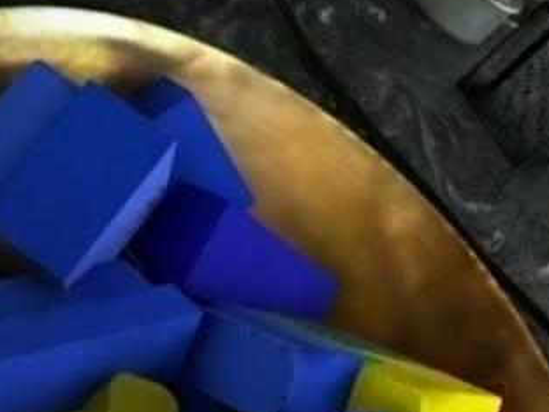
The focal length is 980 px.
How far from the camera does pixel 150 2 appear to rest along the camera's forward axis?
24.49 inches

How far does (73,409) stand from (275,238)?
11.9 centimetres

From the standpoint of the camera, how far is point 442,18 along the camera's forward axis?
3.038 feet

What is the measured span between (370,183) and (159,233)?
12.6 cm

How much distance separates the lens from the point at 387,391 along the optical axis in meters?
0.360

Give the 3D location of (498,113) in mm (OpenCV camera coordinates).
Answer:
(207, -85, 897)

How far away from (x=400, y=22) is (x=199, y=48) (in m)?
0.478

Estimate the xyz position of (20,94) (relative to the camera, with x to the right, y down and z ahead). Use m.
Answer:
(-0.089, -0.039, 0.343)

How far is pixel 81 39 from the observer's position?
39.9 centimetres

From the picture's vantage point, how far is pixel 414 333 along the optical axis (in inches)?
18.66

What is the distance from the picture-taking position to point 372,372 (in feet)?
1.208

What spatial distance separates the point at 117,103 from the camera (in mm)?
346

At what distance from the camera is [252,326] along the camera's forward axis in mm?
370

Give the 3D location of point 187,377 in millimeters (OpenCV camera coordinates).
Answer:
(-32, 64, 370)

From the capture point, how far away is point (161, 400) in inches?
13.24

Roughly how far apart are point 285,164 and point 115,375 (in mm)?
169
